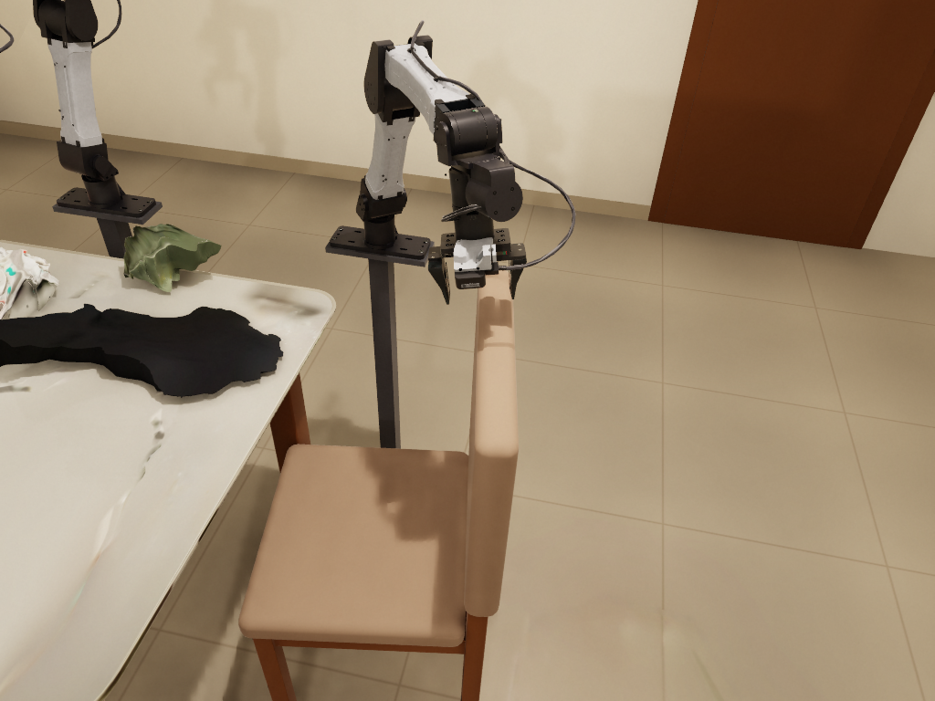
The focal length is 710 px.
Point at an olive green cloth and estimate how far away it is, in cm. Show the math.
Position in the image: (146, 260)
Edges: (125, 242), (197, 268)
Span in pixels = √((197 − 125)² + (268 − 242)²) = 77 px
True span ≈ 15.4 cm
Distance from the camera = focal length × true span ÷ span in pixels = 710 × 15.4 ÷ 77 = 142.0 cm
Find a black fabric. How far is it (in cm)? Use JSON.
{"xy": [203, 344], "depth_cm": 125.0}
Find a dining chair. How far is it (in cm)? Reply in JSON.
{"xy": [387, 560], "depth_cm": 133.8}
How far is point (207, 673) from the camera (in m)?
1.644
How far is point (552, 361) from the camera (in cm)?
251.9
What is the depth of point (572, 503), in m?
2.052
